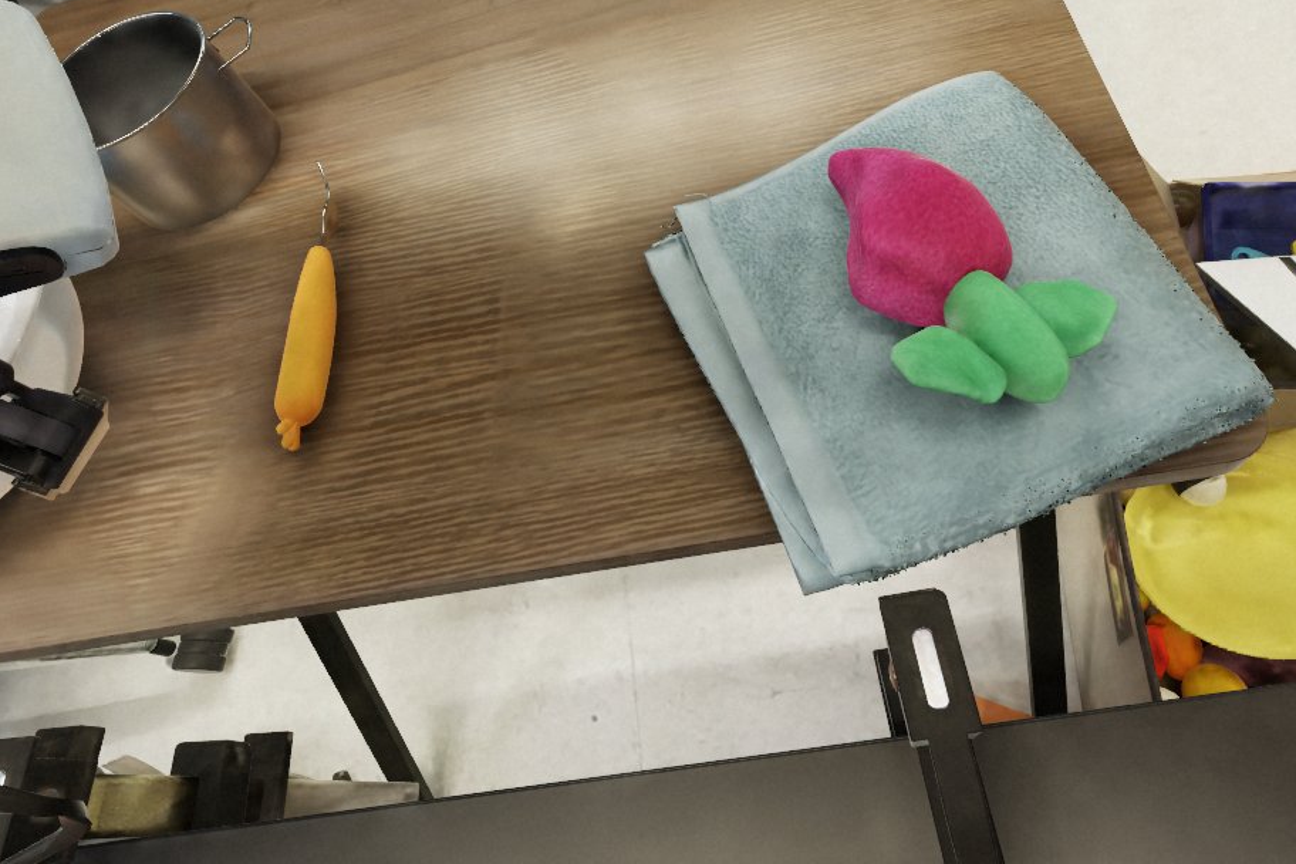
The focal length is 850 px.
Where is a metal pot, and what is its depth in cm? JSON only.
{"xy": [199, 165], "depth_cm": 42.3}
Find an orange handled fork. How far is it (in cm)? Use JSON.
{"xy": [317, 327], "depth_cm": 37.4}
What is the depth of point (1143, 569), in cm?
73.0
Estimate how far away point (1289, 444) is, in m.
0.734
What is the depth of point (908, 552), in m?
0.259
